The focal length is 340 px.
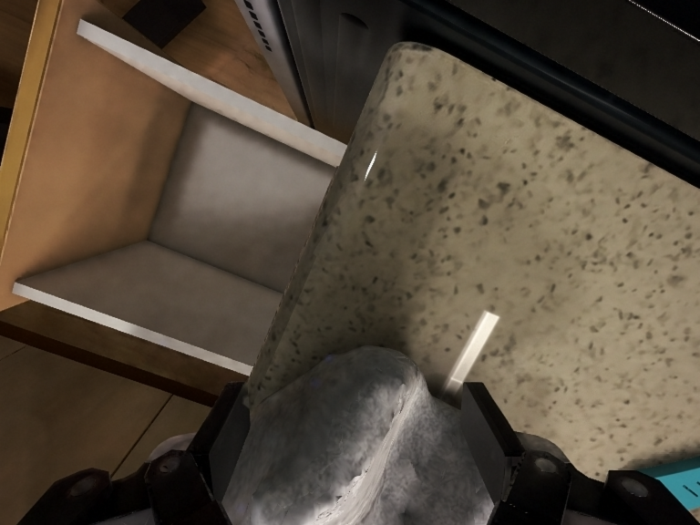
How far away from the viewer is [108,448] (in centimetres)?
76.7

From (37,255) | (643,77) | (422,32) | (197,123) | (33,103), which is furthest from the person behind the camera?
(197,123)

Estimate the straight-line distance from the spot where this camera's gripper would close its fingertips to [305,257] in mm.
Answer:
62

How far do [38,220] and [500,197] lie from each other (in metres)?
0.41

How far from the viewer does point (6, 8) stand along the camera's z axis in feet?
2.79

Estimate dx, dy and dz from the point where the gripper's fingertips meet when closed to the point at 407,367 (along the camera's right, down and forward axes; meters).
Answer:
(0.021, -0.011, -0.010)

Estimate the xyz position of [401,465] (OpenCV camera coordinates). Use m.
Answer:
(0.022, 0.086, 0.145)

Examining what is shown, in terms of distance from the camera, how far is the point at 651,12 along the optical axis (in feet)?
0.29

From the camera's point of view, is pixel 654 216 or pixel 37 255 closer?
pixel 654 216

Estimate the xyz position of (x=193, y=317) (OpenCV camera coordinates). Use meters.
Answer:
(-0.186, 0.066, 0.405)

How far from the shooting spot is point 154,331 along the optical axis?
0.35 m

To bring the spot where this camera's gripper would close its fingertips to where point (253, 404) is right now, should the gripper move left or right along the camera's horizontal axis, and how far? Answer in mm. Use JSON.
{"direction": "left", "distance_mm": 51}

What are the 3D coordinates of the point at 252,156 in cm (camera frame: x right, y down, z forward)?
(-15.7, -17.0, 54.5)

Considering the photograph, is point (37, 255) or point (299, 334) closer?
point (299, 334)

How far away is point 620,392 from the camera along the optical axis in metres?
0.18

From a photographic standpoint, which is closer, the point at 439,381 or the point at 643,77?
the point at 643,77

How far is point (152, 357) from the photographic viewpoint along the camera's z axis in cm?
108.3

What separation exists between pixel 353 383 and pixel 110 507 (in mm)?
76

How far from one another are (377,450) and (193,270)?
488 millimetres

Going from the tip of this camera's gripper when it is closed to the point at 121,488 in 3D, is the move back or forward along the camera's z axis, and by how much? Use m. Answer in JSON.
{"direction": "back", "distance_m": 0.059}

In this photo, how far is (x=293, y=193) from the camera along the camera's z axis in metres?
0.56

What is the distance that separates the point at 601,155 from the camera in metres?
0.15

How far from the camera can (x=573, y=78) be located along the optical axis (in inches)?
5.16

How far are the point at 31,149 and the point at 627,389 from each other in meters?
0.46

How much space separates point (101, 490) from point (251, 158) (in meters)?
0.52

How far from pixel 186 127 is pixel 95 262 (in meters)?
0.24

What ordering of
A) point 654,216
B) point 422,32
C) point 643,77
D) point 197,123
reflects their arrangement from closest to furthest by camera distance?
point 643,77 → point 422,32 → point 654,216 → point 197,123
